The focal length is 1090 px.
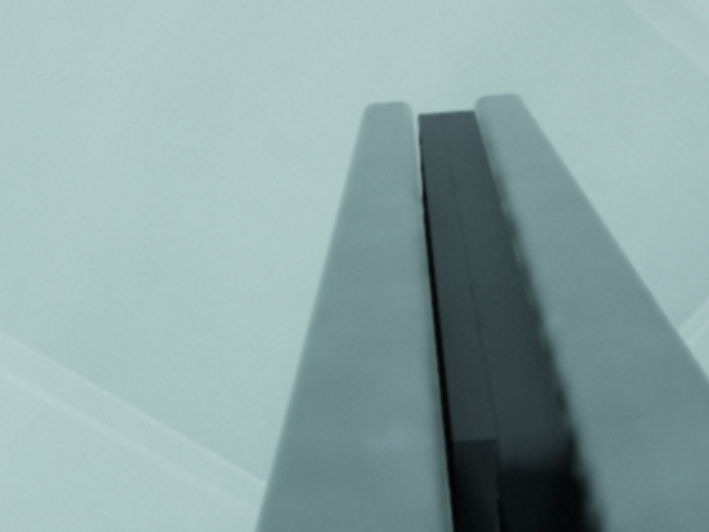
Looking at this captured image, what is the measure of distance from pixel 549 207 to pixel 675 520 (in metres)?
0.031

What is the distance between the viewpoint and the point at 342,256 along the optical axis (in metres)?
0.061

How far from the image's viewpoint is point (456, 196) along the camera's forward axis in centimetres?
7.2

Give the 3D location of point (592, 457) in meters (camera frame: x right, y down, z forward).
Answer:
(0.009, 0.007, 0.042)

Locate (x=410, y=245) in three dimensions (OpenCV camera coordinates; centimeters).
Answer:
(0.3, -0.1, 6.2)

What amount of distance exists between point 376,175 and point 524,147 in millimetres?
11

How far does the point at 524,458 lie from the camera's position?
44mm

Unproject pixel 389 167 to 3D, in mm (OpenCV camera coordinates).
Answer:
(2, -7, 75)

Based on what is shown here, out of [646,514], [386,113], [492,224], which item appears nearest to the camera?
[646,514]

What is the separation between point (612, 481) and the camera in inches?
1.57

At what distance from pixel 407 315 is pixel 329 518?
0.054ft

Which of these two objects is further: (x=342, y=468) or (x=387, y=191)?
(x=387, y=191)

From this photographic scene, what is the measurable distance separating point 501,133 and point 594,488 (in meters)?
0.044

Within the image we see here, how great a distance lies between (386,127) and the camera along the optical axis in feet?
0.277

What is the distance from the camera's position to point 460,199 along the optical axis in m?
0.071

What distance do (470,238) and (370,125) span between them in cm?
2.3

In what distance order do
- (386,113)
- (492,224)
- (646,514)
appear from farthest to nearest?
1. (386,113)
2. (492,224)
3. (646,514)

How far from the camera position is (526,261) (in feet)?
0.196

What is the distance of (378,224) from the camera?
0.215 ft

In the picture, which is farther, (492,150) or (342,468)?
(492,150)

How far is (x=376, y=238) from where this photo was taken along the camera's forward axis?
0.064 meters
